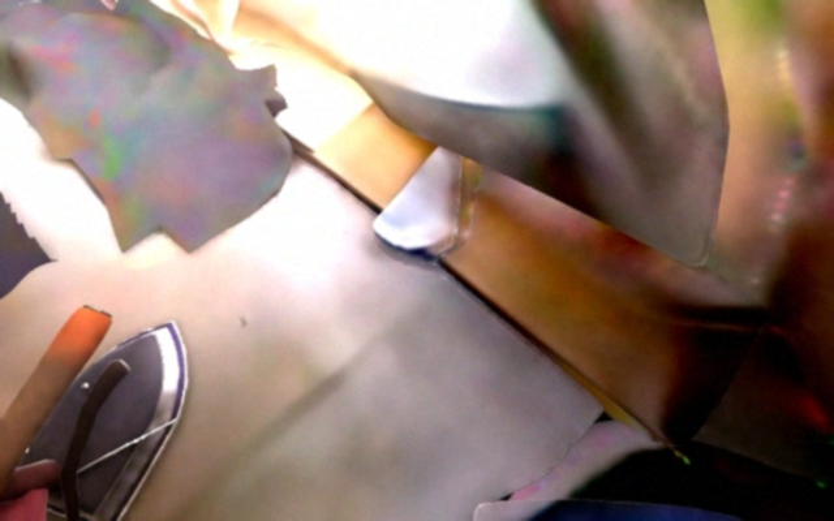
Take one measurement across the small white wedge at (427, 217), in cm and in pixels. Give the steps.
Actual span: about 14.3 cm
Opposite edges: (396, 255), (459, 180)
Span in pixels = sqrt((459 - 396)^2 + (255 - 180)^2) = 98 px
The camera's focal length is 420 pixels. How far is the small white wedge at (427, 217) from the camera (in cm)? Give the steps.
Distance from the camera = focal length * actual span / span in pixels = 420 * 14.3 / 98 = 61.3 cm
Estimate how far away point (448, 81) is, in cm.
56.0
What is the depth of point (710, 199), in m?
0.421
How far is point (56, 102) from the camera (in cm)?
72.6
